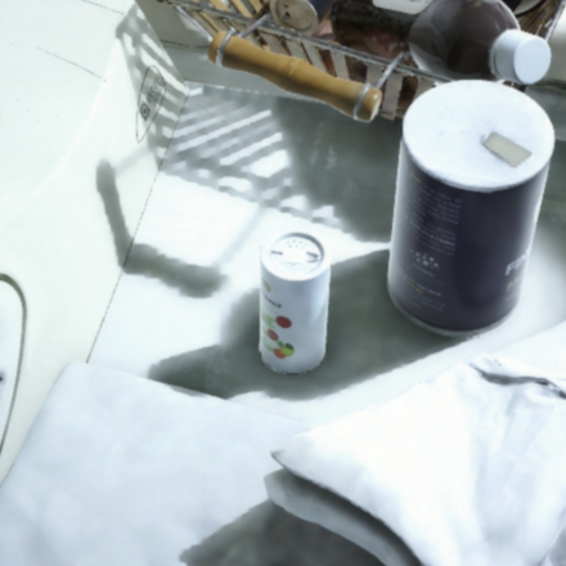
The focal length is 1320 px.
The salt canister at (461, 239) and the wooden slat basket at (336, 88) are 11.4 cm apart.
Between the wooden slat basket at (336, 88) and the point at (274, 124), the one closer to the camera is the wooden slat basket at (336, 88).
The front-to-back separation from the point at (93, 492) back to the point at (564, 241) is 14.8 cm.
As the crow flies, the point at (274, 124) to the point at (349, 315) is 17.7 cm.
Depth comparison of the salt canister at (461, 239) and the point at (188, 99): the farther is the point at (188, 99).
